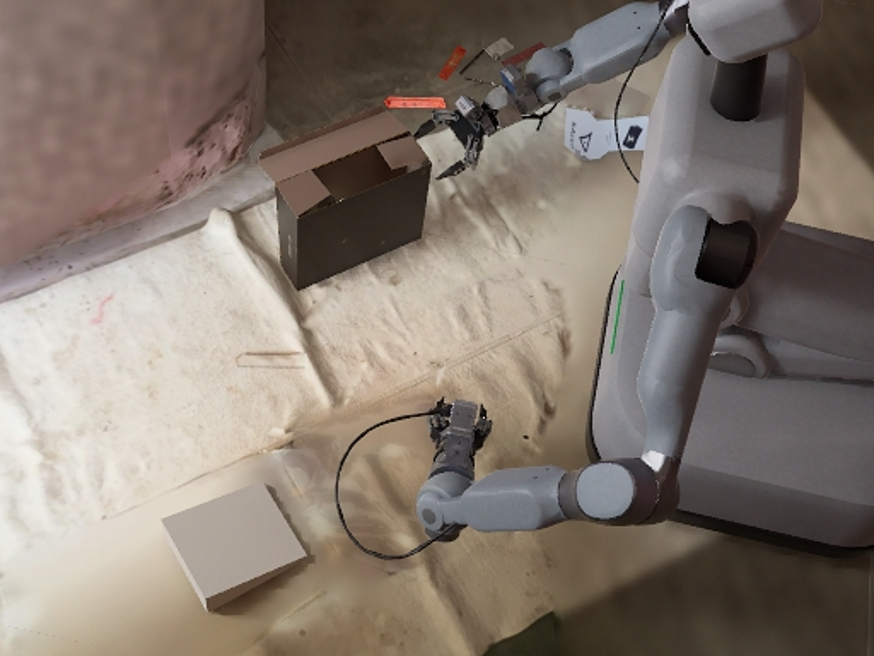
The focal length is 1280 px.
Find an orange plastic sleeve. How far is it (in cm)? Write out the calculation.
Pixel: (429, 99)
Edges: (385, 102), (443, 102)
Size in pixels = 443 - 385 = 58 px
True size ≈ 12.5 cm
Distance from the camera = focal length · true size / size in pixels = 1280 · 12.5 / 58 = 275.9 cm
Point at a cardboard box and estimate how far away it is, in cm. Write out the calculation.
Pixel: (325, 158)
Edges: (278, 221), (431, 162)
Size in pixels = √((431 - 278)² + (221 - 162)²) = 164 px
True size ≈ 30.6 cm
Distance from the camera = focal length · true size / size in pixels = 1280 · 30.6 / 164 = 238.8 cm
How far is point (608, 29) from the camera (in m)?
2.356
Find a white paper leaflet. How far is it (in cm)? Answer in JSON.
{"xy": [596, 134], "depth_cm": 278.9}
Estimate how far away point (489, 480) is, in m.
1.928
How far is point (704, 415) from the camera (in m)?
2.151
